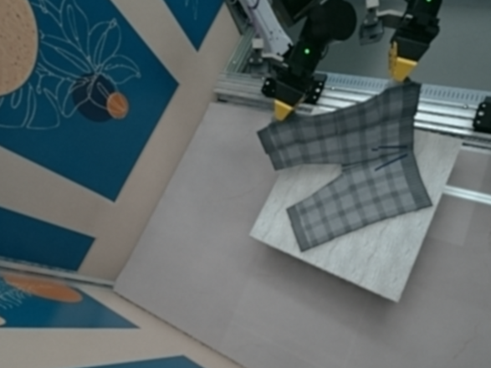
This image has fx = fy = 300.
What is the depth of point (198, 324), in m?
0.802
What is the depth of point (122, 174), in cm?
86.4
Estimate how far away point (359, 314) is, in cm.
69.4
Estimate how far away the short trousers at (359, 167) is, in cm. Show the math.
Real size ≈ 24.9 cm
Endpoints: (339, 108), (379, 221)
Size in pixels = √((379 − 339)² + (221 − 108)²) = 120 px
Distance from the camera = focal length × real size ÷ size in pixels = 300 × 24.9 ÷ 120 = 62.2 cm
